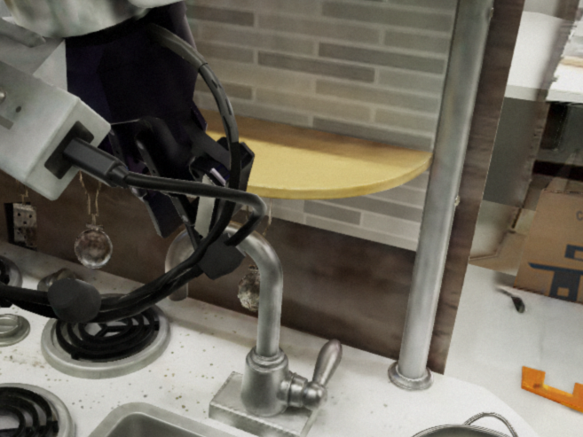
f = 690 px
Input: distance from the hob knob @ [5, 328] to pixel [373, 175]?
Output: approximately 42.9 centimeters
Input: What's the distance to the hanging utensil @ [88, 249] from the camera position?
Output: approximately 74.8 centimeters
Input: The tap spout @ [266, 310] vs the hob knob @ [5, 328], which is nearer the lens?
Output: the tap spout
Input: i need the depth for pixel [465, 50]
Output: approximately 53.8 centimeters
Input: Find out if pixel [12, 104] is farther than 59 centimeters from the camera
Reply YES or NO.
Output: NO
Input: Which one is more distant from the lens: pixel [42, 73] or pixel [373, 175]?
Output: pixel [373, 175]
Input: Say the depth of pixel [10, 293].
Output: approximately 24.6 centimeters
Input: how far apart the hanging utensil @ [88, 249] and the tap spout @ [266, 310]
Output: approximately 26.5 centimeters
